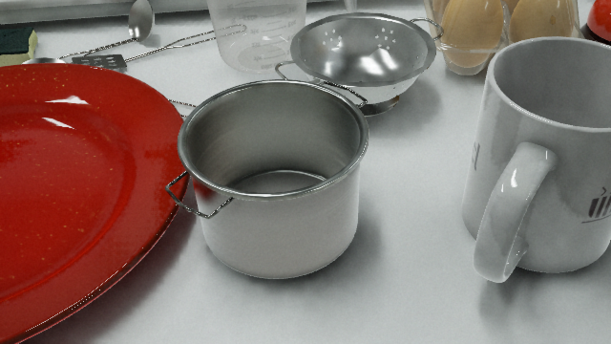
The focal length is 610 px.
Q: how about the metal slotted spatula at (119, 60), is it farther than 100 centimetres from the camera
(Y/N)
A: N
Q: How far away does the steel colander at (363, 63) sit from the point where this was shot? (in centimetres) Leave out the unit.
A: 46.5
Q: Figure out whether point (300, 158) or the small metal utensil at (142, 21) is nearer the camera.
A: point (300, 158)
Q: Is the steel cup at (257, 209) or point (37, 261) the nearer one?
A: steel cup at (257, 209)
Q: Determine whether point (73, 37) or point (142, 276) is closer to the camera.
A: point (142, 276)
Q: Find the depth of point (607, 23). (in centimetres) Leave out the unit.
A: 46.5
